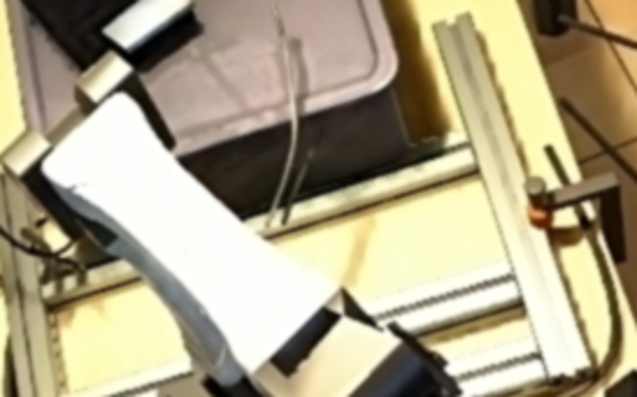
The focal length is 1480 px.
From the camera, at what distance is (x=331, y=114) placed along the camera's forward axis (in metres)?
1.320

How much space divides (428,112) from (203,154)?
0.286 m

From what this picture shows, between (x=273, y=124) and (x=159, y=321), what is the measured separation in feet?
0.907

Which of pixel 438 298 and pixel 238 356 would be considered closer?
pixel 238 356

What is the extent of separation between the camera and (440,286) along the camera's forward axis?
135.6cm

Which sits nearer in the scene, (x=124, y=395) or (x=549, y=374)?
(x=549, y=374)

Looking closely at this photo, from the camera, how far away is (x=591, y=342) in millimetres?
1346

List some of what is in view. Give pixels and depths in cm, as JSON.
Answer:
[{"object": "power brick", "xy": [122, 17], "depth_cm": 131.4}]

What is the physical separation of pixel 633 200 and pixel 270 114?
3.596 ft

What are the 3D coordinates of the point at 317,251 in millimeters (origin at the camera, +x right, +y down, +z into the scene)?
(-1, 52, 1446)

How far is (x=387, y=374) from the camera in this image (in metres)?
0.741

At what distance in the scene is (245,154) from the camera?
134.5cm

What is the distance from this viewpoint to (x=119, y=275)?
4.717 ft

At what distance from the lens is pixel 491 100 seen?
56.24 inches

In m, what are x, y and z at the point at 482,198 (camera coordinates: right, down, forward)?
(0.157, 0.000, 1.432)

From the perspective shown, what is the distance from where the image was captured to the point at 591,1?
2433mm

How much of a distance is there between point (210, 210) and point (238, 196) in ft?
2.031

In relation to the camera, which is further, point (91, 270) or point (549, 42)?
point (549, 42)
